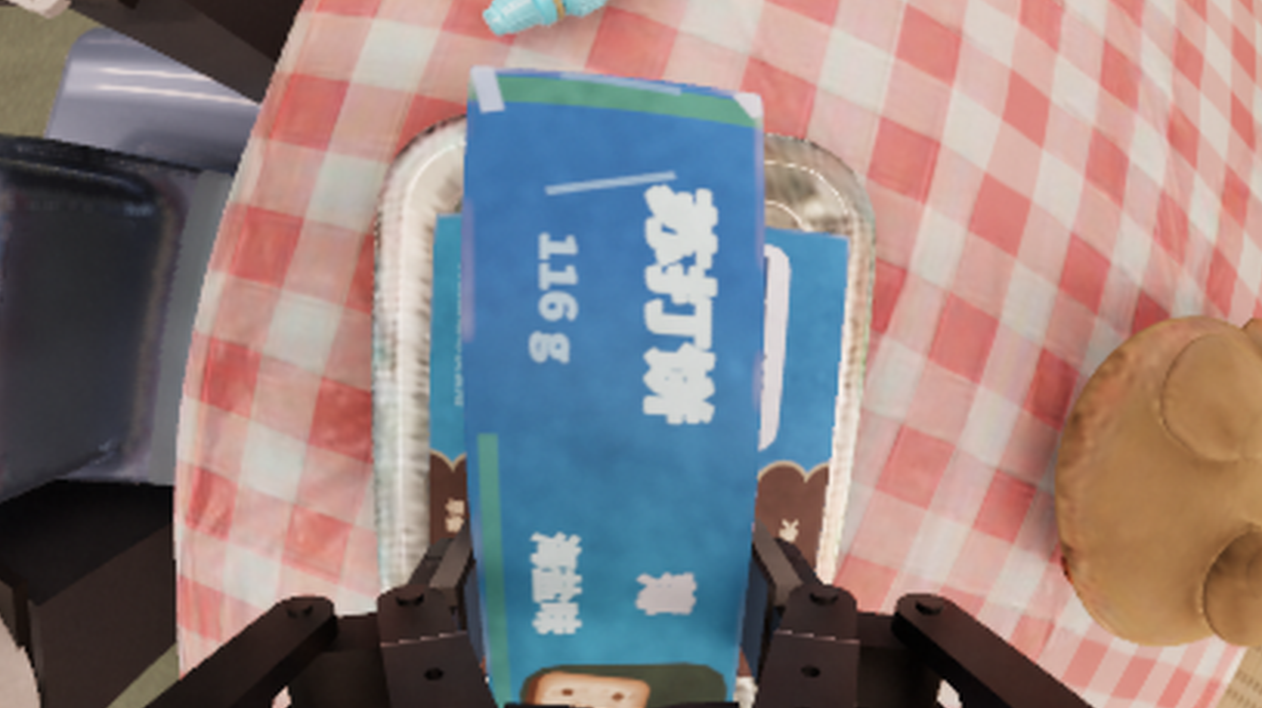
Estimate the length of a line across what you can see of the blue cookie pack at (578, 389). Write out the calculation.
Physical span: about 5.5 cm
Endpoints: (460, 389), (763, 389)
Span in pixels = 763 - 460 = 303 px
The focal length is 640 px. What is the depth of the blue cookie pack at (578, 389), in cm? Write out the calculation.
Distance = focal length * physical span / span in pixels = 640 * 5.5 / 303 = 11.6 cm
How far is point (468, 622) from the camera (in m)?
0.112
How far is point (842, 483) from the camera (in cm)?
24.4
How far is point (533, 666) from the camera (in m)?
0.128
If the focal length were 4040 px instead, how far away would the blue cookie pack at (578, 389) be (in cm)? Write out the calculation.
Distance = focal length * physical span / span in pixels = 4040 * 5.5 / 303 = 73.3 cm
